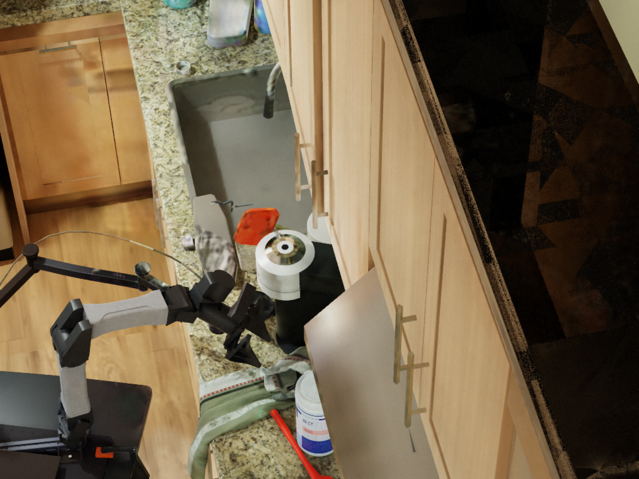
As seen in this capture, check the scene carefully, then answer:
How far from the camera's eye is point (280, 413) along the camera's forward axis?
13.469 feet

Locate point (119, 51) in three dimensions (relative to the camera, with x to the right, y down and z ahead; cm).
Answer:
(-59.8, -56.2, 512.3)

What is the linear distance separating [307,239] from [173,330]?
136.5 centimetres

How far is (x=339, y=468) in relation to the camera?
303.4 cm

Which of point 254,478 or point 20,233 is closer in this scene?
point 254,478

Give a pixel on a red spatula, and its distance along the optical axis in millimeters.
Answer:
(289,438), 4041 millimeters

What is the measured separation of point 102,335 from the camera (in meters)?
5.319

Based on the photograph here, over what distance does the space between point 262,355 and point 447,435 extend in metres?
1.505

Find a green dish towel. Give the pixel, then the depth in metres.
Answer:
(252,396), 4.132 metres

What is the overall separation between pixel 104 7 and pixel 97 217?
837 millimetres

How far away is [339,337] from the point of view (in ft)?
10.352

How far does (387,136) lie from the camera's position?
9.302ft

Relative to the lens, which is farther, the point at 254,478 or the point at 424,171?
the point at 254,478

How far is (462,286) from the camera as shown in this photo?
244.4 cm

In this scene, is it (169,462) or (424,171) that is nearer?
(424,171)

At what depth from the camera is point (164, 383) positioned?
204.81 inches

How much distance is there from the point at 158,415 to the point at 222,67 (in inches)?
42.05

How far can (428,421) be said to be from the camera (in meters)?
2.872

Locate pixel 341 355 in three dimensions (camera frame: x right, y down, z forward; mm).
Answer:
(40, 212, 3133)
